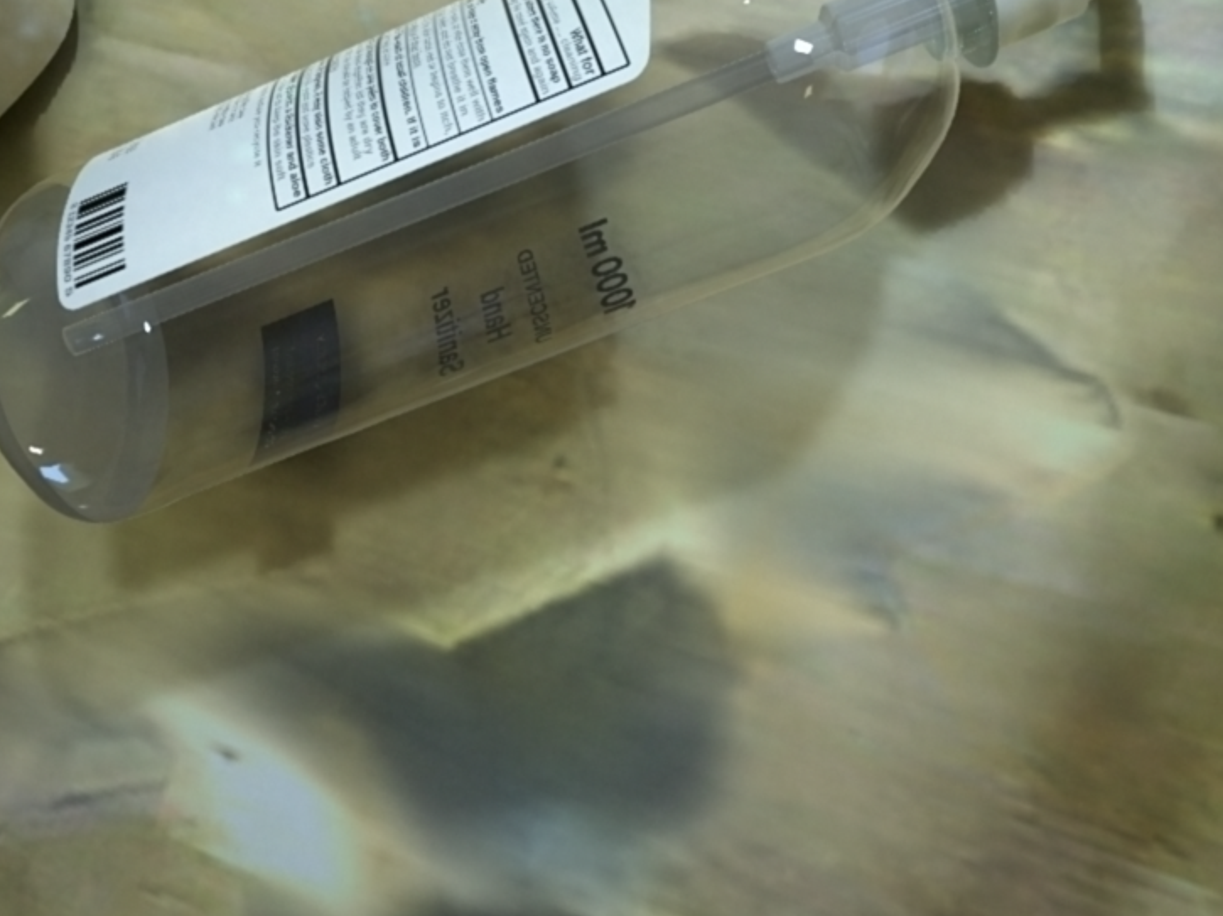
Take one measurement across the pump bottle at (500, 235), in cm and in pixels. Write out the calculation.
True span ≈ 7.7 cm
Opposite edges: (417, 18), (547, 357)
Span in pixels = sqrt((547 - 417)^2 + (357 - 18)^2) = 363 px
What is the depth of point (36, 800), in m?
0.305
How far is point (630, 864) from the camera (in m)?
0.273
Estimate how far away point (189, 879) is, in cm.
29.2
